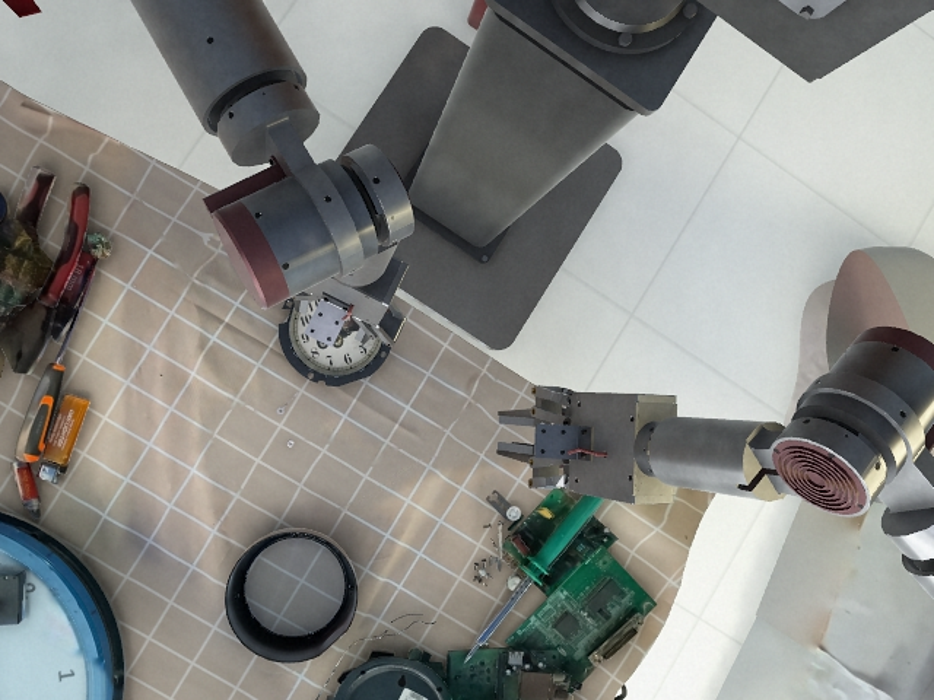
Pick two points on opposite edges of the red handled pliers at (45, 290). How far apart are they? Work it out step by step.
True size ≈ 18.8 cm
Edges: (10, 366), (90, 199)
Size in the image = √((90 - 10)² + (366 - 199)²) = 185 px
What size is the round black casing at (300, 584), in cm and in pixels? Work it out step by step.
True size ≈ 13.7 cm
Edges: (242, 644), (339, 546)
Size in the image = √((339 - 242)² + (644 - 546)²) = 138 px
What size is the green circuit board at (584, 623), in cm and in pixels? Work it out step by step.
True size ≈ 13.3 cm
Edges: (547, 661), (631, 577)
Size in the image = √((631 - 547)² + (661 - 577)²) = 119 px
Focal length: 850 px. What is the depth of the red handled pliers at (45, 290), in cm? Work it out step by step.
Distance = focal length × true size / size in the image = 850 × 18.8 / 185 = 86.4 cm
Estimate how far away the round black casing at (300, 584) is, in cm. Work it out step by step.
Distance = focal length × true size / size in the image = 850 × 13.7 / 138 = 84.4 cm
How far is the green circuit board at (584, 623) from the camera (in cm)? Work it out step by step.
Distance = focal length × true size / size in the image = 850 × 13.3 / 119 = 95.0 cm
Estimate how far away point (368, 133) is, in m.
1.435
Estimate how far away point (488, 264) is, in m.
1.460
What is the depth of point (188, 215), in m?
0.909
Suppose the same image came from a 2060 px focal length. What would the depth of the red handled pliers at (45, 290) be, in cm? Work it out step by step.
Distance = focal length × true size / size in the image = 2060 × 18.8 / 185 = 209.3 cm
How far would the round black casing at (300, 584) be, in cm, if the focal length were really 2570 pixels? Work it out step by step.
Distance = focal length × true size / size in the image = 2570 × 13.7 / 138 = 255.1 cm
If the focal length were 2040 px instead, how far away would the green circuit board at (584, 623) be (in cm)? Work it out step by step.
Distance = focal length × true size / size in the image = 2040 × 13.3 / 119 = 228.0 cm
